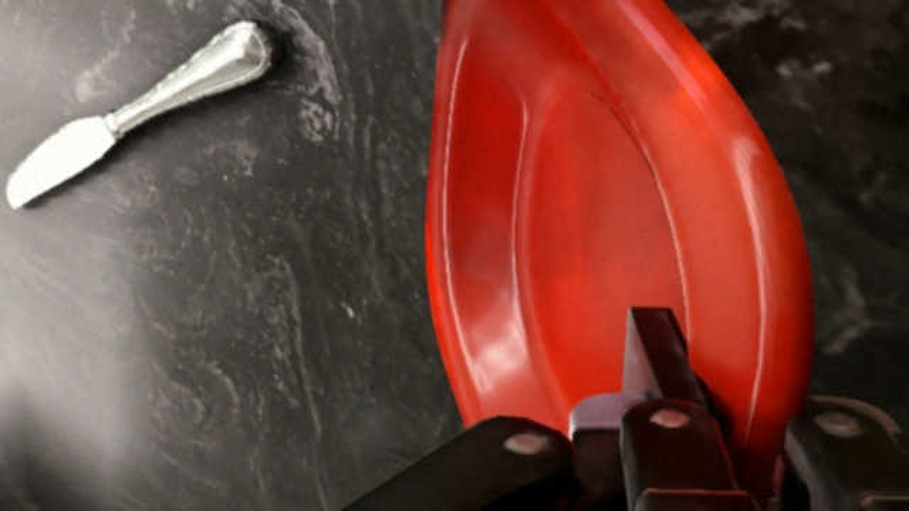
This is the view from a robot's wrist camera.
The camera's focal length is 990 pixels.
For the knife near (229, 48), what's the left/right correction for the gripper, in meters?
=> Left: 0.133 m
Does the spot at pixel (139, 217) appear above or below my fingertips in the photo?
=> Above
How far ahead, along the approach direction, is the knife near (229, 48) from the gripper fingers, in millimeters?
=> 218 mm
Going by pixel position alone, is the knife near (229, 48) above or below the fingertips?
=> Above
